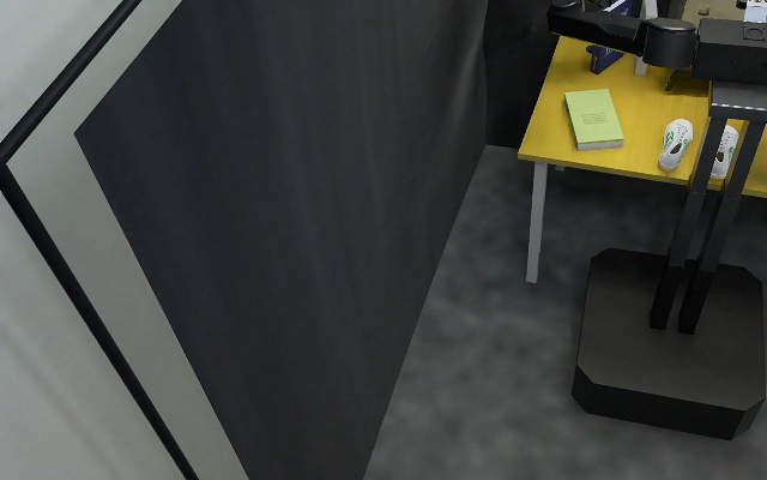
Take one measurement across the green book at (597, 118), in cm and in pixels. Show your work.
Real size ≈ 16.6 cm
Endpoints: (570, 125), (615, 114)
Size in pixels = √((615 − 570)² + (125 − 114)²) = 46 px
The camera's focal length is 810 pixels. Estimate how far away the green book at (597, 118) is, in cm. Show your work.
Depth = focal length × real size ÷ size in pixels = 810 × 16.6 ÷ 46 = 292.3 cm
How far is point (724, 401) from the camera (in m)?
2.63
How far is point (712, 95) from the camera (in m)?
2.09
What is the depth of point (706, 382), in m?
2.68
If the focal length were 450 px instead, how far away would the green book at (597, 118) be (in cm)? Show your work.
Depth = focal length × real size ÷ size in pixels = 450 × 16.6 ÷ 46 = 162.4 cm
